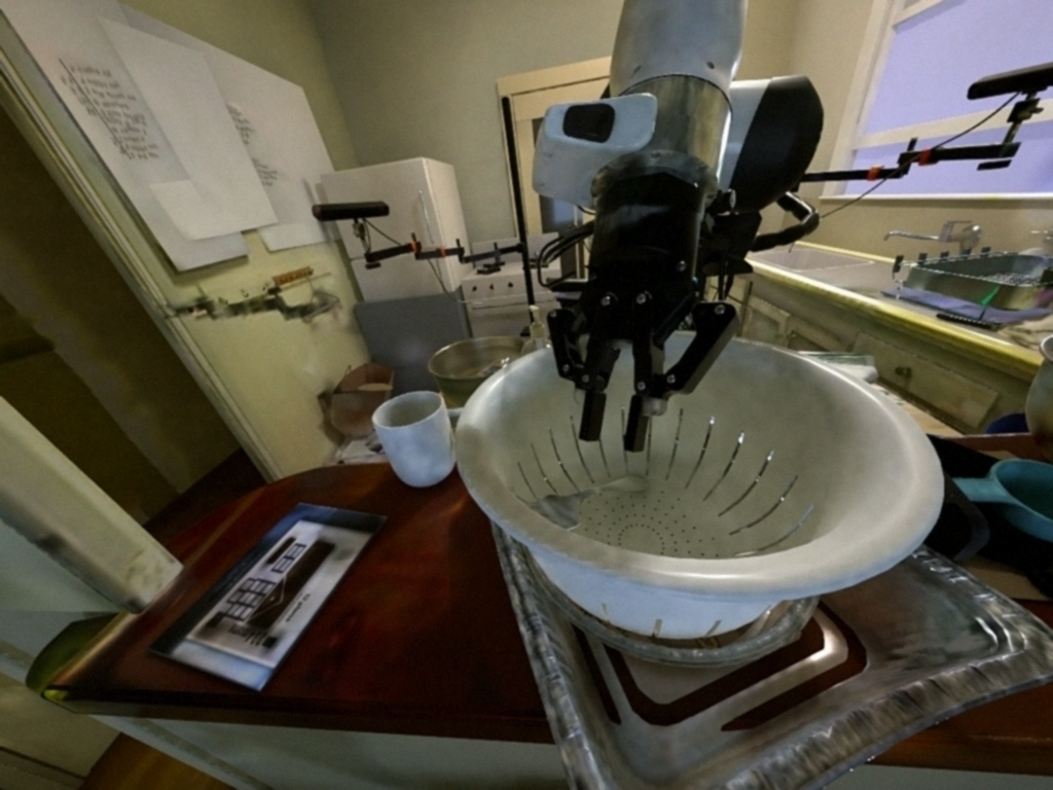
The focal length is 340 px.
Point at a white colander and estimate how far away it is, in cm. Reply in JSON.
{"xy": [798, 404], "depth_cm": 24.0}
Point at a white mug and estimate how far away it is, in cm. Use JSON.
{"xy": [398, 428], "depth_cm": 36.0}
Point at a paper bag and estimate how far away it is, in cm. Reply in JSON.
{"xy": [384, 389], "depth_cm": 201.3}
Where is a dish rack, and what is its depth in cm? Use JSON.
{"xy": [978, 290], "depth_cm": 94.0}
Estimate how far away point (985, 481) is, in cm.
27.9
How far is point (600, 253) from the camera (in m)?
0.23
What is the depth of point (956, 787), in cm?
39.2
